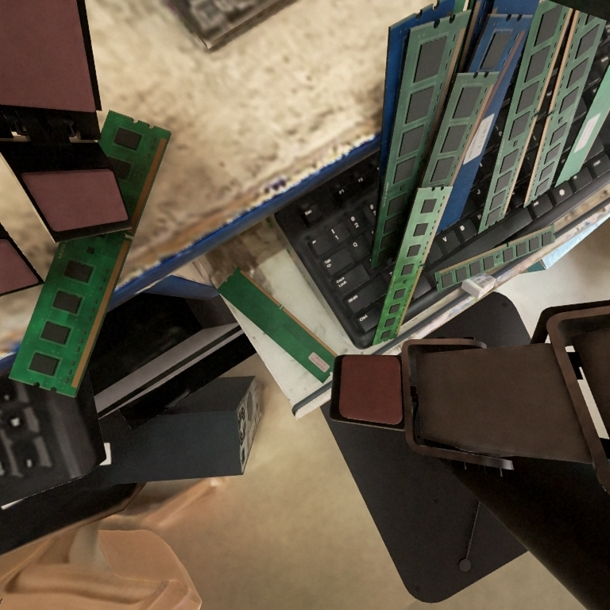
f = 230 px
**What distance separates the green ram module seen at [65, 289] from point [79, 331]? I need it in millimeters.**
21 mm

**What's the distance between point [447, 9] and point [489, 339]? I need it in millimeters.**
635 mm

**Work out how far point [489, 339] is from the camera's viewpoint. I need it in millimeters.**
552 mm

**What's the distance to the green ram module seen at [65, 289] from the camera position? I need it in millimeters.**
107 mm

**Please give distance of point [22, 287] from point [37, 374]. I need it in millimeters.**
46 mm

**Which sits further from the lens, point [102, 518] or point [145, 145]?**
Point [102, 518]

